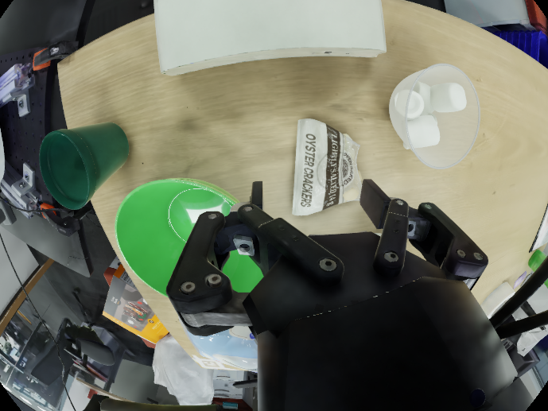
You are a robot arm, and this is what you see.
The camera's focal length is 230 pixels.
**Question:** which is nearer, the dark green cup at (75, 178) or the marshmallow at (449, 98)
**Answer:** The marshmallow, it seems.

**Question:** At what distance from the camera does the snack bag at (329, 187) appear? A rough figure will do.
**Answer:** 9 inches from the camera.

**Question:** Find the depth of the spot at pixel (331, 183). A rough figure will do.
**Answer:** Around 8 inches.

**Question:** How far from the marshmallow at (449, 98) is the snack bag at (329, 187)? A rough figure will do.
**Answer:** 6 inches or so.

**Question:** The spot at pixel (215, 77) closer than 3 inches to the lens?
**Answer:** no

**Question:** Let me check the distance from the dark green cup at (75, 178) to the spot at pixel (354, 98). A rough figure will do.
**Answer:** Close to 12 inches.

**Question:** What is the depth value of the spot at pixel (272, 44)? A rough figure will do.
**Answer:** 5 inches, roughly.

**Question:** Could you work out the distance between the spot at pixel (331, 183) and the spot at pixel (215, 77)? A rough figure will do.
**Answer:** approx 6 inches

